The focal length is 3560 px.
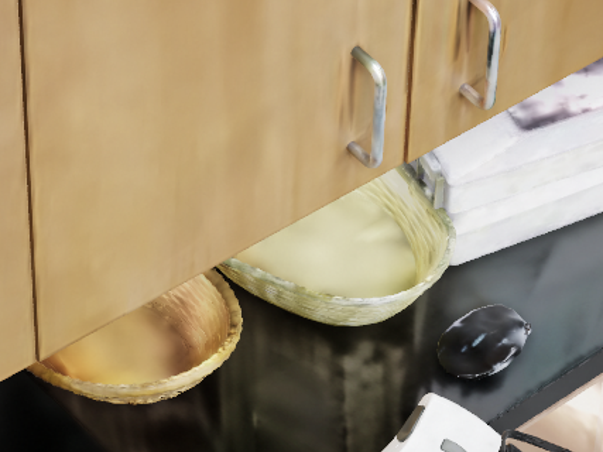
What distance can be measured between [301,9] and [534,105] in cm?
38.7

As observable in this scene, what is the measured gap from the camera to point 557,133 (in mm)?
2864

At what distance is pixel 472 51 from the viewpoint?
106.64 inches

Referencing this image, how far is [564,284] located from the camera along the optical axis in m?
2.92

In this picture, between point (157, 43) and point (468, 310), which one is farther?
point (468, 310)

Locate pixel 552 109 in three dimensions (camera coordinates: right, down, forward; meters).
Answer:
(0.203, -0.094, 2.871)

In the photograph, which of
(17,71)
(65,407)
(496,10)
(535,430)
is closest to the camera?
(17,71)

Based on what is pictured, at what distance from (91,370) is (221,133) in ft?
1.13

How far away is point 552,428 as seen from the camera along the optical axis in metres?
3.03

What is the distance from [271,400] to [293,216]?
199 mm

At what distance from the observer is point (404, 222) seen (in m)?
2.94

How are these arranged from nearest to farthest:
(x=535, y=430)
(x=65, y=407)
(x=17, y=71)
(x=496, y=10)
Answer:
(x=17, y=71) < (x=496, y=10) < (x=65, y=407) < (x=535, y=430)

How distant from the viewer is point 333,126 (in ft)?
8.70

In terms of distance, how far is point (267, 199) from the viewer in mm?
2654

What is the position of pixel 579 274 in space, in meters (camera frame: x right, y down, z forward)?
(0.229, 0.040, 2.928)

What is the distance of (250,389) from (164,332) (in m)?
0.09

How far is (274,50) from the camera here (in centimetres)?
254.9

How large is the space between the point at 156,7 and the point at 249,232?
0.930 ft

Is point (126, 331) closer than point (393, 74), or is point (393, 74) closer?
point (393, 74)

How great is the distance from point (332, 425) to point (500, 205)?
242 mm

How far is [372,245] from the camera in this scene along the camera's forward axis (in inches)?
115.82

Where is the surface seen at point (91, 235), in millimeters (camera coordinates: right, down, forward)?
(-150, 7, 2540)

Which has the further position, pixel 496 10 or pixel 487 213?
pixel 487 213
